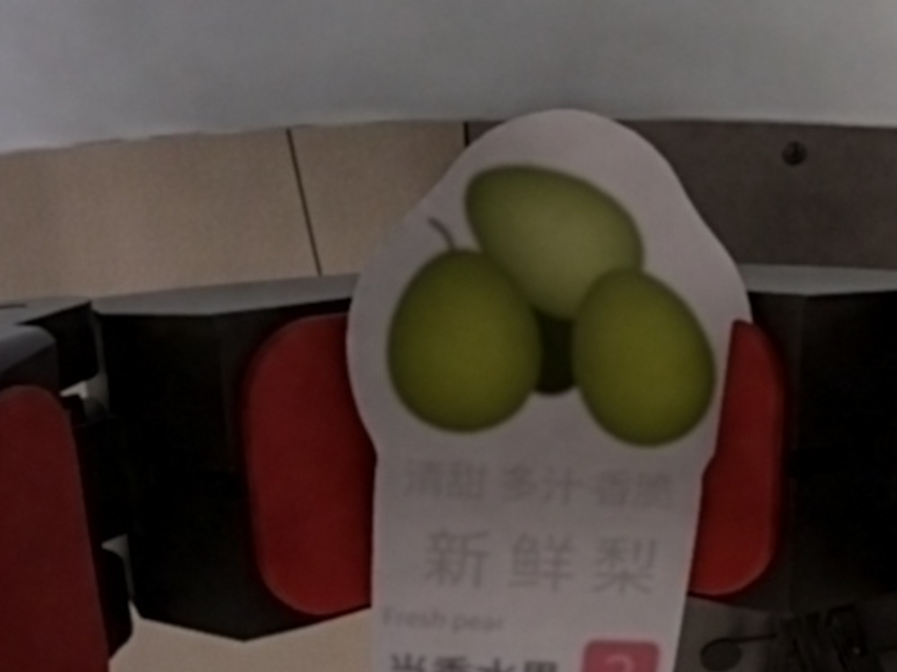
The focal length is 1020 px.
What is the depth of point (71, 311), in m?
0.104
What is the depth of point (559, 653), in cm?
12.2
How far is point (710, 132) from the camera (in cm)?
48.5
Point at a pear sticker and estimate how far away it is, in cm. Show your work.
Location: (504, 590)
Edges: (359, 411), (717, 425)
Span in pixels = sqrt((717 - 359)**2 + (425 - 411)**2) = 358 px
Actual span ~ 4.0 cm
Depth = focal length * actual span / span in pixels = 1020 * 4.0 / 358 = 11.4 cm
